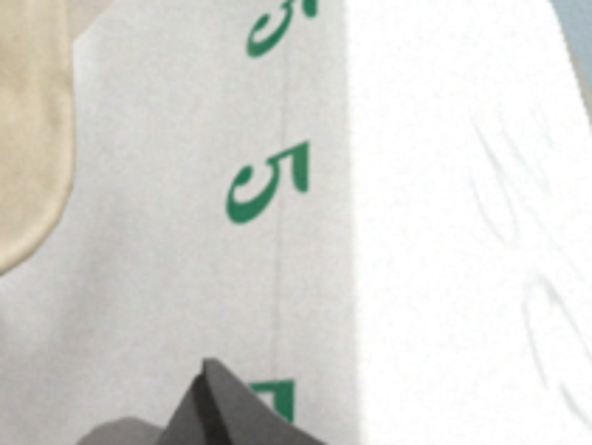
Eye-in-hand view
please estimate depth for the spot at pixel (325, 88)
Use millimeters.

141 millimeters

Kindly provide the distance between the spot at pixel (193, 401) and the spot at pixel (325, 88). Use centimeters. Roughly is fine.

8 centimeters

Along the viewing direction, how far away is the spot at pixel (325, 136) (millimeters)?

134 millimeters

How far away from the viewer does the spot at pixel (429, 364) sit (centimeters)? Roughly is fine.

11 centimeters

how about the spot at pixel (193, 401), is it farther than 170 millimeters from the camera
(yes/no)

No

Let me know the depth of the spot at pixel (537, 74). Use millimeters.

236 millimeters

